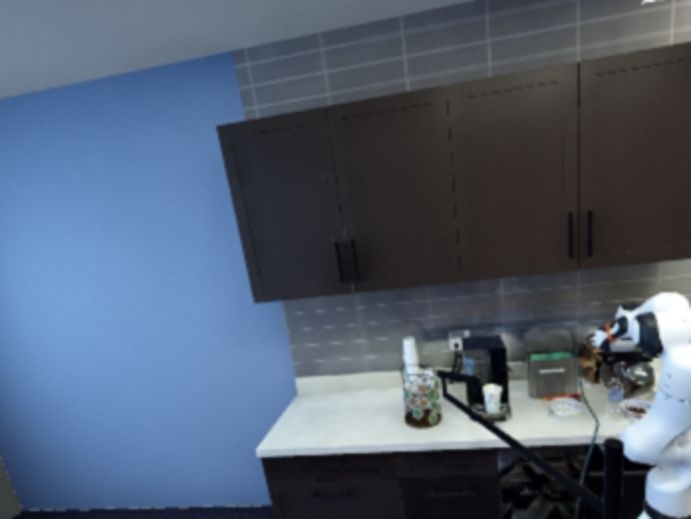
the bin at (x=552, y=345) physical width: 0.24 meters
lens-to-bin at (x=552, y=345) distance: 1.96 meters
